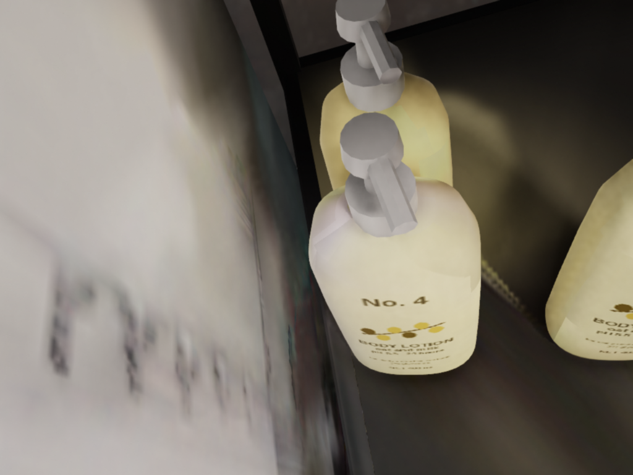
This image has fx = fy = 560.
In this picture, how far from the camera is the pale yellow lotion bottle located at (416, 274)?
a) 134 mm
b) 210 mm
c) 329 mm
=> b
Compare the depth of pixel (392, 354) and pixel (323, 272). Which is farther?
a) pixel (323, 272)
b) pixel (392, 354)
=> b
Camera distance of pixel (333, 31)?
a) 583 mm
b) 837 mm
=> a
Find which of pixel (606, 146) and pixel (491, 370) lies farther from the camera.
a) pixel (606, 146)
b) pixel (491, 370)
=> a
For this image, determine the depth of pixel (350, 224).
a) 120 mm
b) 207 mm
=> b
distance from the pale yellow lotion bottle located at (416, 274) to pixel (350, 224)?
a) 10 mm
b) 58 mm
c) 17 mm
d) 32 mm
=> d
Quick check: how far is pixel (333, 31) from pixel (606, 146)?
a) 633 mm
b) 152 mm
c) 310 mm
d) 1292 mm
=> c
